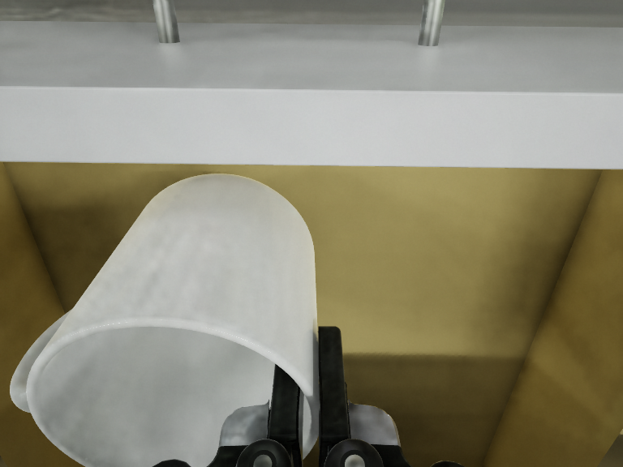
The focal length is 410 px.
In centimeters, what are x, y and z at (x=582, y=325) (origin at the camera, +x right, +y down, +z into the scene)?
(14.9, 5.1, 22.8)

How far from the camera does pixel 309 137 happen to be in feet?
0.335

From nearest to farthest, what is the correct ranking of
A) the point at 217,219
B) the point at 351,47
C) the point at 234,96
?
the point at 234,96 < the point at 217,219 < the point at 351,47

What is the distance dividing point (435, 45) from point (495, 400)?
0.876ft

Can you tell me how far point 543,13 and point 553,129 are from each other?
909mm

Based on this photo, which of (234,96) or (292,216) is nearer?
(234,96)

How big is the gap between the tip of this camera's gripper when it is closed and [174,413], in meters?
0.062

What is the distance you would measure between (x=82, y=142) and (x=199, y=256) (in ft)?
0.133

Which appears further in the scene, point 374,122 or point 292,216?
point 292,216

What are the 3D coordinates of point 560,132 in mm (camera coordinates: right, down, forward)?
(61, -25, 101)

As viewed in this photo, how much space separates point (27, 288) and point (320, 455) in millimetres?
213

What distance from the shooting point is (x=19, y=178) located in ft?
0.721

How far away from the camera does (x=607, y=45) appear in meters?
0.164

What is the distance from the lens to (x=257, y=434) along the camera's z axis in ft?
0.327

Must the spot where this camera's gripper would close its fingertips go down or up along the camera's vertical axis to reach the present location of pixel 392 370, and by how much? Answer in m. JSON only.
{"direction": "down", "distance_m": 0.062}

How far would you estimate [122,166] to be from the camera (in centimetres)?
21.5

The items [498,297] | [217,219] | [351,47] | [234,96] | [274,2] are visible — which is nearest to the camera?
[234,96]

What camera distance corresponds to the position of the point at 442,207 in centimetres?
22.6

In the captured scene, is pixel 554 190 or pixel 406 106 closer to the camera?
pixel 406 106

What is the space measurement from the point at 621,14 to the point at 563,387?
2.936 ft

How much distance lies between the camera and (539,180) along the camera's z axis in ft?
0.711

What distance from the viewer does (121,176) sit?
21.8 cm

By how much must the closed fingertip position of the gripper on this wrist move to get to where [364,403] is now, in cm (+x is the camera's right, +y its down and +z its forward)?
(4.1, 9.4, 18.3)

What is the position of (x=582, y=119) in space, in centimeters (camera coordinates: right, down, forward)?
(6.5, -2.7, 9.9)

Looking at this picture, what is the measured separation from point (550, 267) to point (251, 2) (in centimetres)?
77.6

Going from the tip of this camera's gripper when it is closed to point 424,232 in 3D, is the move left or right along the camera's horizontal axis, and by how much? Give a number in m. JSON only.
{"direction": "right", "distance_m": 0.065}

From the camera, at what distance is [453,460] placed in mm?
355
